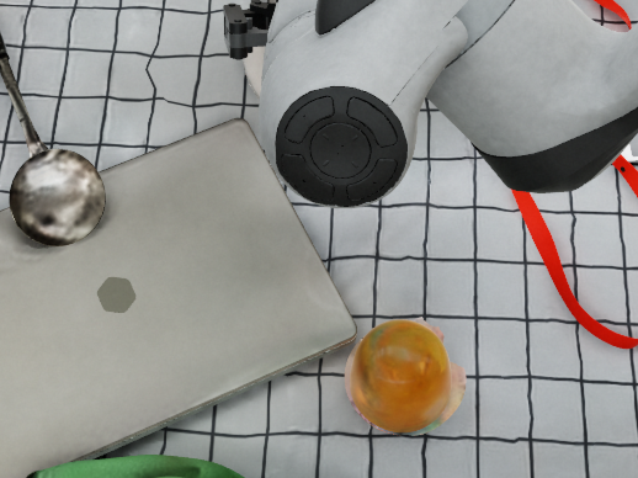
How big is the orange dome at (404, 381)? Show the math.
Actual size ≈ 8.6 cm
Edges: (373, 329), (433, 429)
Size in pixels = √((433 - 373)² + (429 - 329)²) = 117 px
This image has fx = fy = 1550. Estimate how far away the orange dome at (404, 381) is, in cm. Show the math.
Distance = focal length × actual size / size in pixels = 1550 × 8.6 / 117 = 113.9 cm
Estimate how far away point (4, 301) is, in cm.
115.7
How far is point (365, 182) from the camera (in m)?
0.806
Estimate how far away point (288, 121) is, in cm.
80.2
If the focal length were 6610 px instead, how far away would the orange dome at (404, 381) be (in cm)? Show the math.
Distance = focal length × actual size / size in pixels = 6610 × 8.6 / 117 = 485.9 cm
